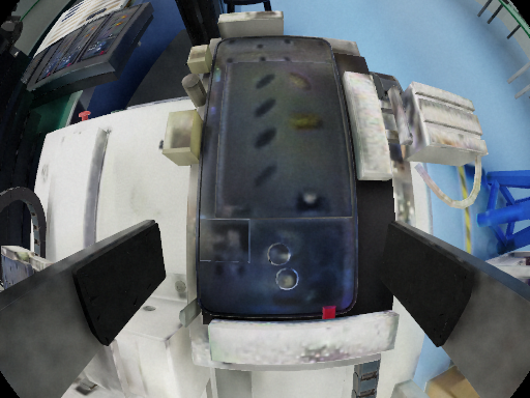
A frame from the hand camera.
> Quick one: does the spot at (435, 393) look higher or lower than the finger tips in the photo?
lower
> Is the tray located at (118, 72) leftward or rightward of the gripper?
left
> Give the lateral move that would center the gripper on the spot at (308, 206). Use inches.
right 0.6 in
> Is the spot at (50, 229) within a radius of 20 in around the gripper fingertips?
yes
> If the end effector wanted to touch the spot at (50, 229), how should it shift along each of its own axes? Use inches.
left 11.1 in, down 1.4 in, forward 3.6 in
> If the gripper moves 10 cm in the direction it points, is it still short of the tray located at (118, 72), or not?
yes
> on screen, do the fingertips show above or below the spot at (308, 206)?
below
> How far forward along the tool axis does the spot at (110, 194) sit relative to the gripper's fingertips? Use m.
0.122 m
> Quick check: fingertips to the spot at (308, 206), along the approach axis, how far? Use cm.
2.2 cm
